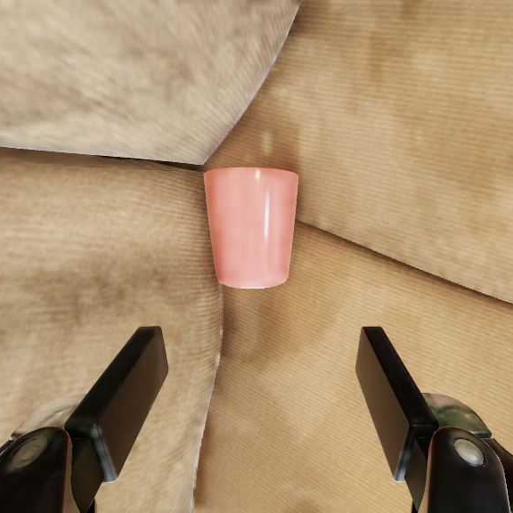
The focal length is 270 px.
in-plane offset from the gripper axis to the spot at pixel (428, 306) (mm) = right by 112; down by 35
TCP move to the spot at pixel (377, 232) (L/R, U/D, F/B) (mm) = right by 76; up by 13; forward by 94
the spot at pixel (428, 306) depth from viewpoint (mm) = 187
